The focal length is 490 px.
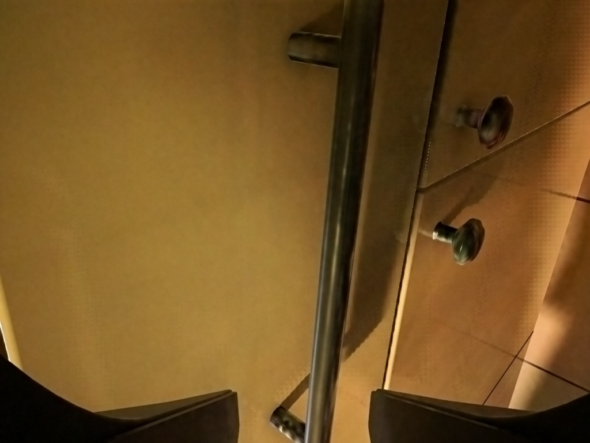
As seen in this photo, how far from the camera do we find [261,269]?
0.186 metres

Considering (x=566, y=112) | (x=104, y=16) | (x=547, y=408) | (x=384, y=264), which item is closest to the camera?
(x=104, y=16)

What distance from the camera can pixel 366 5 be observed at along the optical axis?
5.33 inches

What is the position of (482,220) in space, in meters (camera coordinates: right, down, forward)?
(0.150, -0.001, 0.390)

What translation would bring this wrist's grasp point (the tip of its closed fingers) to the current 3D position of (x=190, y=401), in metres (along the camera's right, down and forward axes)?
(-0.018, -0.015, -0.037)

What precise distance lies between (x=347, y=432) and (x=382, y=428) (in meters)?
0.235

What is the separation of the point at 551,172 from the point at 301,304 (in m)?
0.429

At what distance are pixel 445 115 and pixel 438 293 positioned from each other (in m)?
0.149

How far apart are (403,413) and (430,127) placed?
0.690 feet

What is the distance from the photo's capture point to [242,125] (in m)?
0.154

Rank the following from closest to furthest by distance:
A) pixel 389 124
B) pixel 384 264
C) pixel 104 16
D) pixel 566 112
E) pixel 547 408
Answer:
pixel 104 16 → pixel 389 124 → pixel 384 264 → pixel 566 112 → pixel 547 408

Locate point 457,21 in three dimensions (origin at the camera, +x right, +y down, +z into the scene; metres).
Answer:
(0.081, -0.100, 0.244)

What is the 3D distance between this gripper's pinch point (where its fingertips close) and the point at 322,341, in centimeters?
7.3

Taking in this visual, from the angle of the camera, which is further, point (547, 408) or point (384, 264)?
point (547, 408)

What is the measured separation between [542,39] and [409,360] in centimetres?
25.5

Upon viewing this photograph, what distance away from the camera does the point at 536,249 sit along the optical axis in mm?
611

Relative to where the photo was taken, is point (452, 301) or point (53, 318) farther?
point (452, 301)

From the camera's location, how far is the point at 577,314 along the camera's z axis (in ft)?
2.953

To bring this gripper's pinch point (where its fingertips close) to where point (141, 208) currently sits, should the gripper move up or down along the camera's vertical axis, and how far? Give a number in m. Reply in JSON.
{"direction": "up", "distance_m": 0.047}

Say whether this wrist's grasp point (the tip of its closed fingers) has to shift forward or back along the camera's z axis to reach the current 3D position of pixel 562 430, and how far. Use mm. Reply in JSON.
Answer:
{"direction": "back", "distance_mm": 75}

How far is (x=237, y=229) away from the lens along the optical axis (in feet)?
0.550

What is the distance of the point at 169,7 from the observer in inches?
4.78

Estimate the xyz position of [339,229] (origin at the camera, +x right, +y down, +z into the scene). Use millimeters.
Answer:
(15, 3, 165)

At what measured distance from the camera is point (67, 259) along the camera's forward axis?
122 millimetres

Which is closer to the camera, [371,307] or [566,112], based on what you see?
[371,307]

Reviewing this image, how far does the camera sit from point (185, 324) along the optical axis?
0.535 ft
